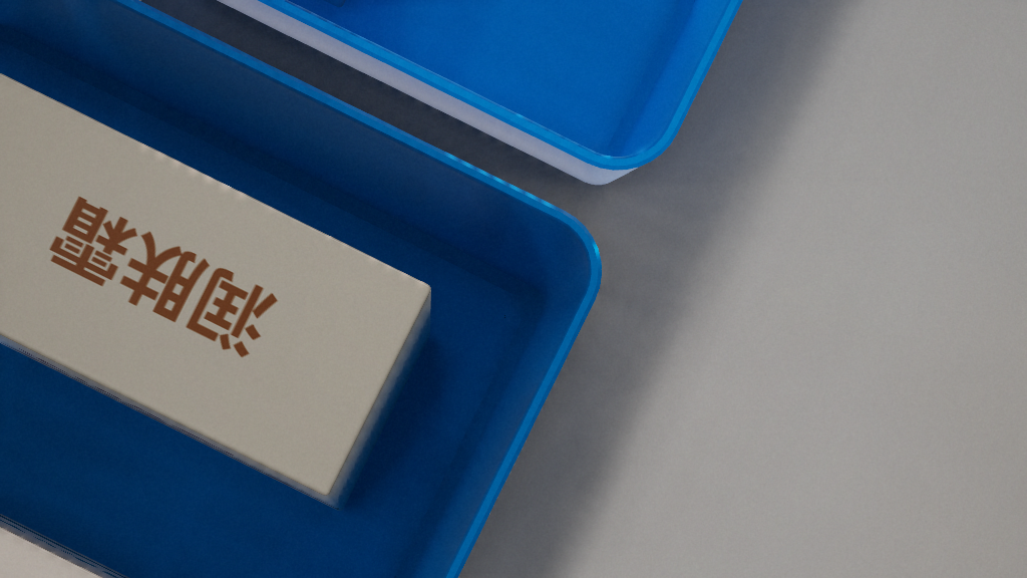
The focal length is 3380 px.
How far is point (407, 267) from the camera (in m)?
0.674
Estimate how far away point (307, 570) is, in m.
0.668
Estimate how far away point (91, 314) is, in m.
0.575
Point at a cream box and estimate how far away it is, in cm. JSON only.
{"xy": [315, 373], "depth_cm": 57.5}
